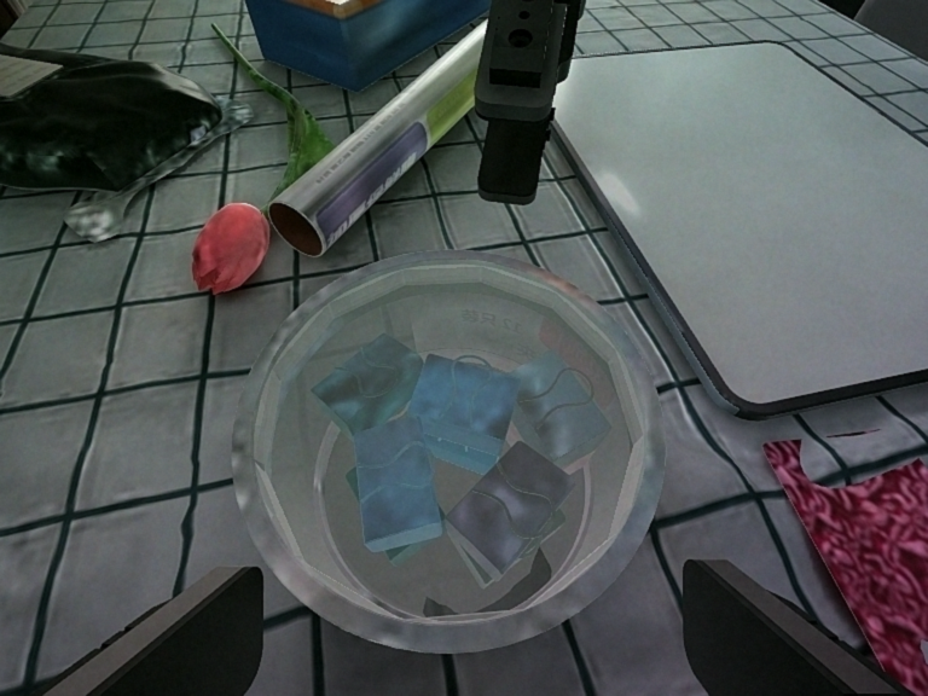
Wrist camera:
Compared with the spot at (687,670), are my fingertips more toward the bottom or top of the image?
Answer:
top
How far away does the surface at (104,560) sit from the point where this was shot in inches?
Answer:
~5 inches
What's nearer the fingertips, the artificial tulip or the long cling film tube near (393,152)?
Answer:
the artificial tulip
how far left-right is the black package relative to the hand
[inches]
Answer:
left: 7 inches
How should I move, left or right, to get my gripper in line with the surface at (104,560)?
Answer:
left
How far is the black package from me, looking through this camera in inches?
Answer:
~9 inches
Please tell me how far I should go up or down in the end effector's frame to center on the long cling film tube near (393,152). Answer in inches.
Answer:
up: 6 inches
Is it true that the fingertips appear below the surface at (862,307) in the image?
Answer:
yes
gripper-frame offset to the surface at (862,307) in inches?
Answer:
right: 7 inches, then up: 3 inches, then forward: 4 inches
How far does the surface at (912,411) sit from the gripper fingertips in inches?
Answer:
~8 inches
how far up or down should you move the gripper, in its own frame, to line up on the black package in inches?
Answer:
up: 7 inches
